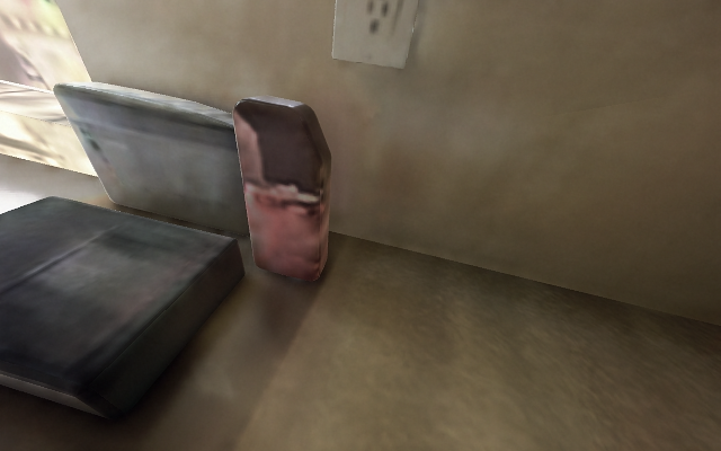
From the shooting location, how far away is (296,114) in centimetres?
15.7

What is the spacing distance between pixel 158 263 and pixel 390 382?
0.205 metres

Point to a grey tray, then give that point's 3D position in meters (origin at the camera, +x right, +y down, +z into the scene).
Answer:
[198, 160], at (-0.169, -0.068, 0.239)

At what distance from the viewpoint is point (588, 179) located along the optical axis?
0.748 ft

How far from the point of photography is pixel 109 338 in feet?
0.439

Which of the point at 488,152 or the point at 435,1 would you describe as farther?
the point at 488,152

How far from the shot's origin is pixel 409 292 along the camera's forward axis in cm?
25.5

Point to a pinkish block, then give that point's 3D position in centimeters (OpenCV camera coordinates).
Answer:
(291,165), at (-5.2, -4.6, 17.3)

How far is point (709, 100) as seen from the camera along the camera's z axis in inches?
7.15

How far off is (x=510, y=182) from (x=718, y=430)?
0.850 feet

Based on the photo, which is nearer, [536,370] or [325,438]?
[325,438]

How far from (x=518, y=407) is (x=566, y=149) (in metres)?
0.229

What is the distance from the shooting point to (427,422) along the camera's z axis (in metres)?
0.160

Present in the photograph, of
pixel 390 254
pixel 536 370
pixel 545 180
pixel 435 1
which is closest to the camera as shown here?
pixel 435 1

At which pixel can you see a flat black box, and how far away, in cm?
(116, 338), 13.4 cm

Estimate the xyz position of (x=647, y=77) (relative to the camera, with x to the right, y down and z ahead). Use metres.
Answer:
(0.227, -0.117, 0.181)

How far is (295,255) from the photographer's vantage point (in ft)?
0.739

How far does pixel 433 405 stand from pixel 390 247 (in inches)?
7.05

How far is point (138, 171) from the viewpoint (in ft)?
0.862

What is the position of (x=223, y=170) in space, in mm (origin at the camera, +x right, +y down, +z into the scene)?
(-144, -57, 240)
